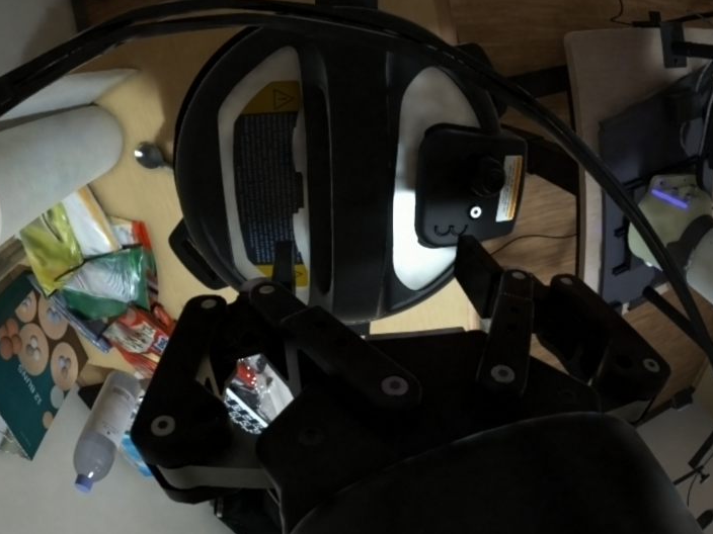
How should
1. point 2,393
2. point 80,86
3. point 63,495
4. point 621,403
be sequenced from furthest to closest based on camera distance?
1. point 63,495
2. point 2,393
3. point 80,86
4. point 621,403

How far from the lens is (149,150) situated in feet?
1.527

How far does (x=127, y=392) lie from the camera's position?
615 mm

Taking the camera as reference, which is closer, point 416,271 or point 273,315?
point 273,315

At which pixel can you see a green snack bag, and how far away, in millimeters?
(94, 288), 499 millimeters

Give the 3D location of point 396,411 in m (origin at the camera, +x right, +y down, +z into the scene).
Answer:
(0.008, 0.029, 0.071)

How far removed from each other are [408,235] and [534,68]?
128.1 centimetres

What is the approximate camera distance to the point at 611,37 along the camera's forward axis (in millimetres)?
413

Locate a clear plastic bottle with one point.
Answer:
[105,415]

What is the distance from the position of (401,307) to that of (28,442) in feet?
2.081

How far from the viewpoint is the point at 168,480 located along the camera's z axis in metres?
0.069

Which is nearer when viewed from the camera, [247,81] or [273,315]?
[273,315]

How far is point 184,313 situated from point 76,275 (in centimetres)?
55.1

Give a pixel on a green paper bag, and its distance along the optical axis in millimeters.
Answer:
[20,334], 427 millimeters

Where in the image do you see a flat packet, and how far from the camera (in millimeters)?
[121, 229], 511 millimeters

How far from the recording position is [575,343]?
0.122 meters

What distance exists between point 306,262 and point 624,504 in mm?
262

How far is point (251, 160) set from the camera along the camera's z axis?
0.238 meters

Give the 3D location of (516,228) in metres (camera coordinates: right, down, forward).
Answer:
(0.663, -0.161, 1.457)

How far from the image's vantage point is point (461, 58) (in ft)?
0.348

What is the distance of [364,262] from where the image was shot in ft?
0.745
